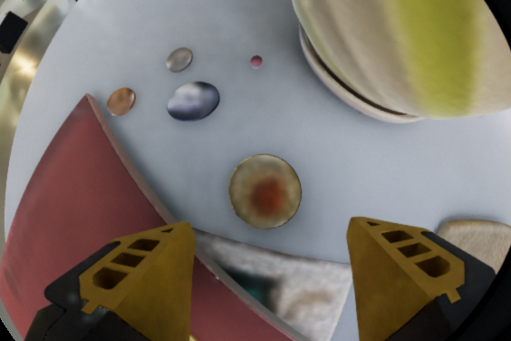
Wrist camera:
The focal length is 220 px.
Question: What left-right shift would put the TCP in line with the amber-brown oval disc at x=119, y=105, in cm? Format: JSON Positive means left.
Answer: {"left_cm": 11.8}

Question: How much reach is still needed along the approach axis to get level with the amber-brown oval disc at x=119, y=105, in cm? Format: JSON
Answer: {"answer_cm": 7.5}

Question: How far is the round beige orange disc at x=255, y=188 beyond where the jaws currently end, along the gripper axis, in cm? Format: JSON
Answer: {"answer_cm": 3.9}

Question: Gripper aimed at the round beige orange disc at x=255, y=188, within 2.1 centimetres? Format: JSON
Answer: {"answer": true}

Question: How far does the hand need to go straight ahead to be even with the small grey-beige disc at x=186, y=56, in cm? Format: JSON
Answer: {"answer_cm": 9.9}

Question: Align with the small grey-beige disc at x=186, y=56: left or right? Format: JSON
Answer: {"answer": "left"}

